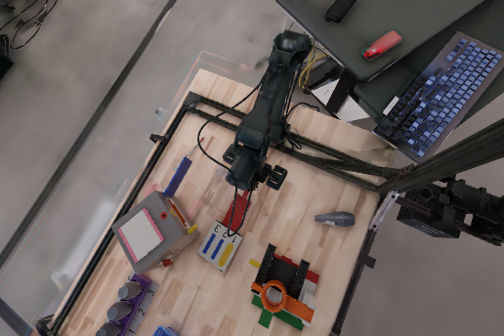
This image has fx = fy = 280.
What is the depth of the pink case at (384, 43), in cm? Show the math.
Actual size: about 11.9 cm
Edge pixels: (364, 56), (398, 35)
Apparent size = sqrt((398 - 364)^2 + (56 - 35)^2) = 40 px
Depth = focal length * actual size / apparent size = 280 * 11.9 / 40 = 83.3 cm
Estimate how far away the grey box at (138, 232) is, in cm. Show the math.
Actual size: about 11.1 cm
Edge pixels: (128, 220), (152, 249)
Apparent size = sqrt((152 - 128)^2 + (249 - 220)^2) = 38 px
Depth = focal length * actual size / apparent size = 280 * 11.1 / 38 = 81.8 cm
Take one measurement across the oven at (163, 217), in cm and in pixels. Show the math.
Actual size: about 19.6 cm
Edge pixels: (145, 198), (188, 243)
Apparent size = sqrt((188 - 145)^2 + (243 - 198)^2) = 62 px
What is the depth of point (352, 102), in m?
1.685
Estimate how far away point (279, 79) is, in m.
0.630
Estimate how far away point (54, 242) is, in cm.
189.5
